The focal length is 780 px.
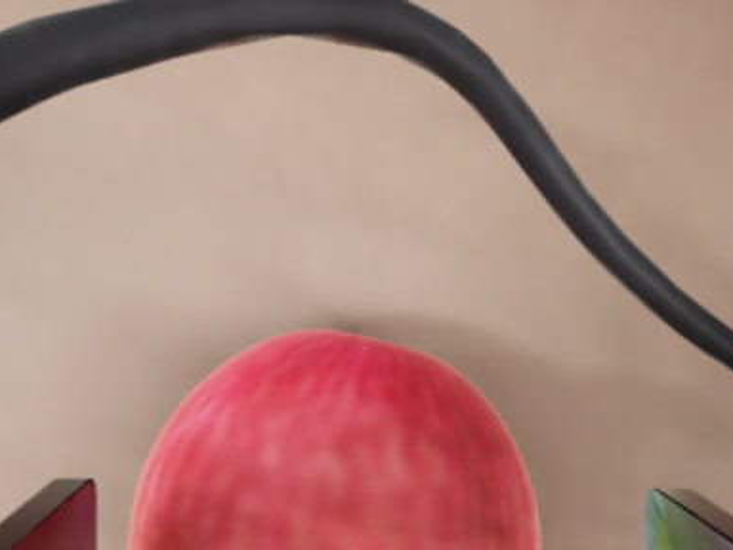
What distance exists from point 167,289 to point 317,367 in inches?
2.57

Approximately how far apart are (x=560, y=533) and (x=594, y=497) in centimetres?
1.2

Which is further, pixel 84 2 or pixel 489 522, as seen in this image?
pixel 84 2

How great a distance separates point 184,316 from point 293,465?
7.5 cm

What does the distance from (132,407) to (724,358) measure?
13.0cm

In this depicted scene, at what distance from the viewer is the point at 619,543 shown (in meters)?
0.191

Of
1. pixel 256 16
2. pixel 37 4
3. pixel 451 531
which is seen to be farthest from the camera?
pixel 37 4

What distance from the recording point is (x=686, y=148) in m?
0.190

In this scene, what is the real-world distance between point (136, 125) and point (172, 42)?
0.133 meters

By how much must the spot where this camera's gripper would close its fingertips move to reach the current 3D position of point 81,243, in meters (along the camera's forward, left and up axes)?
(0.048, 0.066, 0.049)

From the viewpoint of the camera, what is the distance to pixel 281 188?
18.5 centimetres

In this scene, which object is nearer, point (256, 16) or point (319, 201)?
point (256, 16)

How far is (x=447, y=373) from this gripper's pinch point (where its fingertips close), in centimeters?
3.0

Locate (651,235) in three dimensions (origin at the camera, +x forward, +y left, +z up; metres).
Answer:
(0.190, -0.068, 0.009)

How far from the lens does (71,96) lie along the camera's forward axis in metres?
0.182

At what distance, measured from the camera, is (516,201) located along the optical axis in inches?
7.41

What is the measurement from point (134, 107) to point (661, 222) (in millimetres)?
129

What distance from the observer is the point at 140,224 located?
7.22 inches

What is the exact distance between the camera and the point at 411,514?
11.8cm

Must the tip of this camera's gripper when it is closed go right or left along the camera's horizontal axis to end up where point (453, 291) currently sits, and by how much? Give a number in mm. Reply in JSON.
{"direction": "right", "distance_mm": 22}

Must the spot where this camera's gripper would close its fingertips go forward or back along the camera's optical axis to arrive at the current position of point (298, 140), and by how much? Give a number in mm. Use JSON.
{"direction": "forward", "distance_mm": 51}

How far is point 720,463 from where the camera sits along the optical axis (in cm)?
19.2

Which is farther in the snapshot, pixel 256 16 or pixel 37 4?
pixel 37 4

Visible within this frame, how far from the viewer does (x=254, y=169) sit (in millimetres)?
185

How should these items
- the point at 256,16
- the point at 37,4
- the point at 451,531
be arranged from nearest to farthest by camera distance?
the point at 256,16
the point at 451,531
the point at 37,4

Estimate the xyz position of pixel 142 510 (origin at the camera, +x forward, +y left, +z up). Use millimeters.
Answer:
(131, 38, -40)

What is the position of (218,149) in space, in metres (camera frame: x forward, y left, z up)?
(0.184, 0.035, 0.030)
